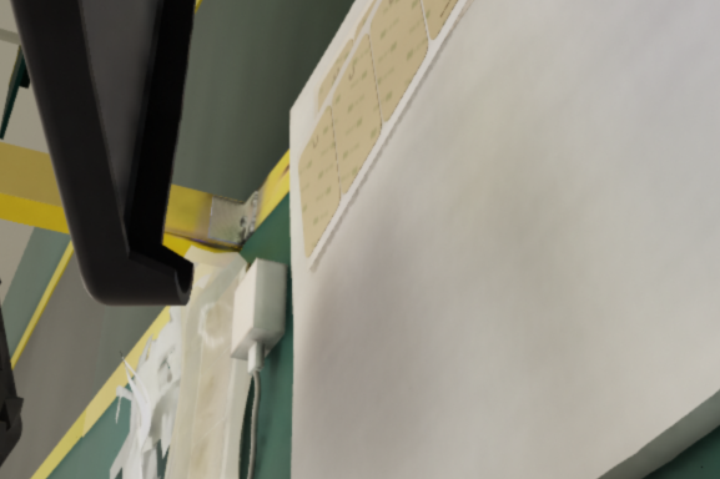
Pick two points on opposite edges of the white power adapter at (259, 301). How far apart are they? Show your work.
Actual size ≈ 5.6 cm
Edges: (257, 341), (262, 258)
Apparent size = √((262 − 257)² + (341 − 258)²) = 83 px
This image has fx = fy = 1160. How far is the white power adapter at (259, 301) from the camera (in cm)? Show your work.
Distance from the camera = focal length × actual size ÷ apparent size = 1160 × 5.6 ÷ 83 = 78.3 cm
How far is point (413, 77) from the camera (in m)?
0.555
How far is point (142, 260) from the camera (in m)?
0.145
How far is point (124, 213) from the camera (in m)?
0.171
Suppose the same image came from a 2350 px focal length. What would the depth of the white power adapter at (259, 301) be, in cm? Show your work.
Distance from the camera = focal length × actual size ÷ apparent size = 2350 × 5.6 ÷ 83 = 158.6 cm
